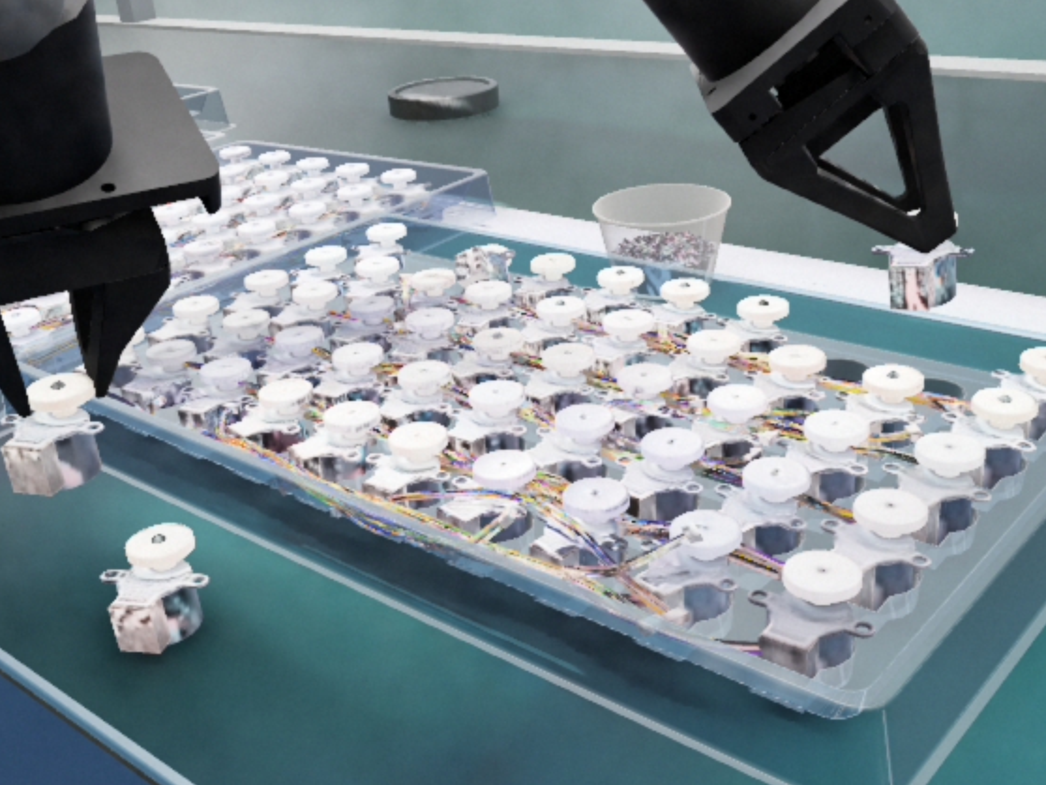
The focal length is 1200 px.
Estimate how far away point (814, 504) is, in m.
0.398
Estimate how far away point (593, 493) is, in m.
0.390
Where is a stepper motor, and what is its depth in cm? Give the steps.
Location: (49, 441)
Edge pixels: (39, 380), (63, 490)
Apparent size = sqrt((63 - 39)**2 + (490 - 380)**2) = 113 px
Real size ~ 3.8 cm
Depth = focal length * real size / apparent size = 1200 * 3.8 / 113 = 40.4 cm
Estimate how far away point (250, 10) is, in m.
1.900
